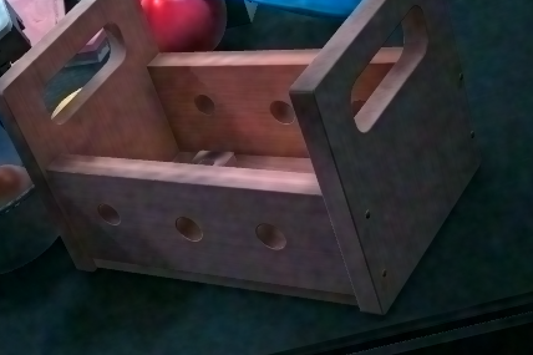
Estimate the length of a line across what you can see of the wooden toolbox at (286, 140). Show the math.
True size ≈ 24.0 cm
Endpoints: (26, 169), (473, 120)
Size in pixels = √((473 - 26)² + (169 - 120)²) = 450 px
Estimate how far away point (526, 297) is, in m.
0.464
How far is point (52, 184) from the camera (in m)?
0.597
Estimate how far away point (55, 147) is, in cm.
59.4
